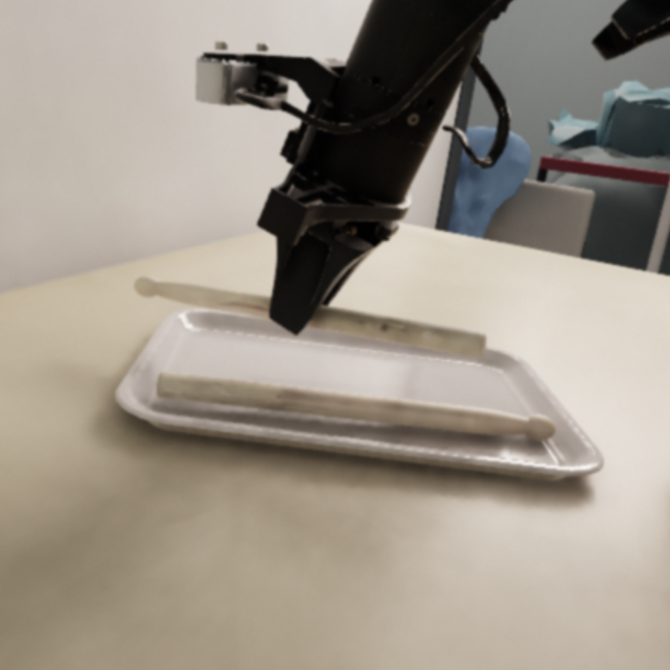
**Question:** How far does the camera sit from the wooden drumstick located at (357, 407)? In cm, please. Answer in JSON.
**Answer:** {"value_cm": 40.8}

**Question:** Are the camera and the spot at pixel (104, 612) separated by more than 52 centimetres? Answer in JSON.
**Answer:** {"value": false}

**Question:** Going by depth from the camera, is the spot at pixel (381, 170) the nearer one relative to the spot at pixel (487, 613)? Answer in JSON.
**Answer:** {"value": false}

